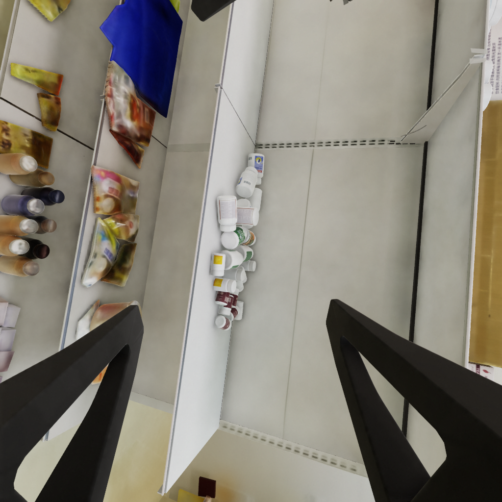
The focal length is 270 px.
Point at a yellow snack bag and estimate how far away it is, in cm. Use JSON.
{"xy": [25, 73], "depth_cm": 81.9}
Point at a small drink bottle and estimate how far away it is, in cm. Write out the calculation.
Pixel: (36, 181)
Opposite edges: (13, 183), (52, 175)
Apparent size = sqrt((52 - 13)**2 + (183 - 175)**2) = 40 px
Actual size ~ 12.9 cm
Distance = focal length * actual size / apparent size = 270 * 12.9 / 40 = 87.1 cm
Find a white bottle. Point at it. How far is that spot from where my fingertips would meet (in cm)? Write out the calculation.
Where the fingertips would meet: pixel (236, 313), depth ~ 11.0 cm
White bottle: pixel (225, 213), depth ~ 63.9 cm
Ahead = object depth - fingertip depth = 63.9 - 11.0 = 52.9 cm
Right of the fingertips ~ -5.6 cm
Down from the fingertips ~ -11.7 cm
Total distance = sqrt(ahead**2 + right**2 + down**2) = sqrt(52.9**2 + (-5.6)**2 + (-11.7)**2) = 54.5 cm
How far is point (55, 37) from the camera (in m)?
0.91
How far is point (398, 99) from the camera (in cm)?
77.0
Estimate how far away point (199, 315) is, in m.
0.62
